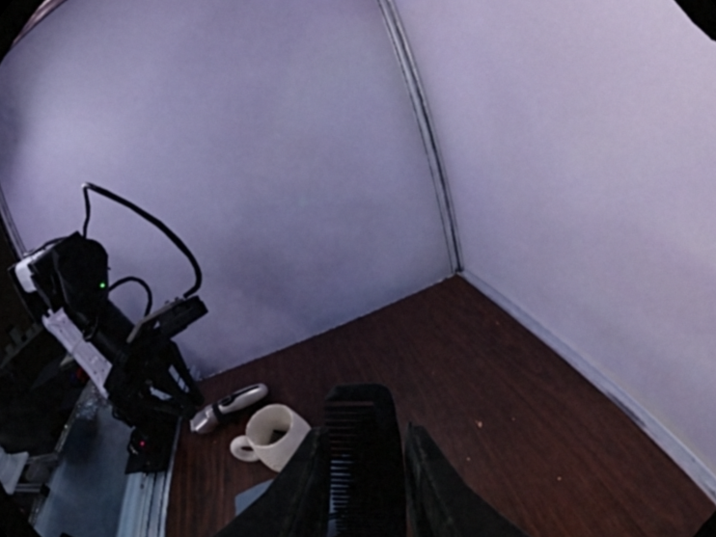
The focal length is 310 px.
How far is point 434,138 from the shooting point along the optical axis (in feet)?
1.97

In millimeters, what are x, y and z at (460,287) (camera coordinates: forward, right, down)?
(647, 227, 42)

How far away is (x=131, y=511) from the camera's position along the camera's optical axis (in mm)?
315

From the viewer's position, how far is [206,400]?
560 mm

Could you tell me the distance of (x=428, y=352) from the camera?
514 mm

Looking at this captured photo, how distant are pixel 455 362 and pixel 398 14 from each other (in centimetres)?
68.7

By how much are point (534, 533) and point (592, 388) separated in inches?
8.83

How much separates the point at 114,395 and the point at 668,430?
86.8cm

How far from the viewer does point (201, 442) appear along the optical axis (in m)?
0.46

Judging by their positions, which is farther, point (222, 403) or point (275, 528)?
point (222, 403)

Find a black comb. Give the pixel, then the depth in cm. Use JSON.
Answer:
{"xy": [382, 523], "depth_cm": 8.9}

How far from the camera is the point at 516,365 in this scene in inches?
16.50

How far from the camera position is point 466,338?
0.51 metres

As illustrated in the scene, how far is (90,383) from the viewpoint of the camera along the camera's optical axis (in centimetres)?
75.3

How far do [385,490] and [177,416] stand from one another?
0.64m

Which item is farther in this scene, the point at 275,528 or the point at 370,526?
the point at 370,526

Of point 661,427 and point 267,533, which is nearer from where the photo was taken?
point 267,533

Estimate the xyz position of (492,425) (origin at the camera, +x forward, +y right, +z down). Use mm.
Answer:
(349, 182, 213)
